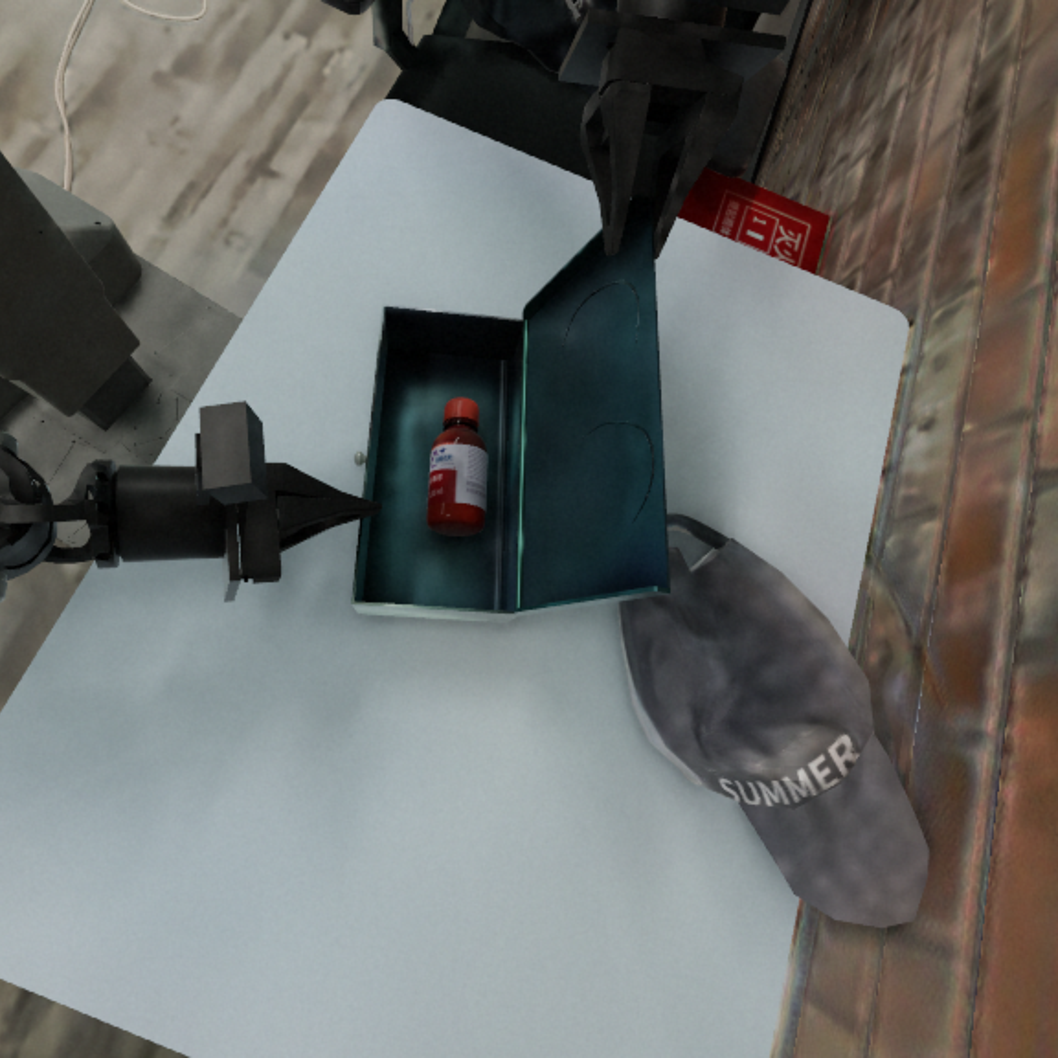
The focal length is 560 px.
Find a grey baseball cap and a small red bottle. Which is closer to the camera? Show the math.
Grey baseball cap: at (816, 779), depth ≈ 32.0 cm
Small red bottle: at (461, 472), depth ≈ 43.2 cm
Compare the depths: 32.0 < 43.2
Answer: grey baseball cap
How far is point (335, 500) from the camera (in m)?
0.360
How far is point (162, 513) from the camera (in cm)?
31.0
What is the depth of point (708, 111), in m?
0.290
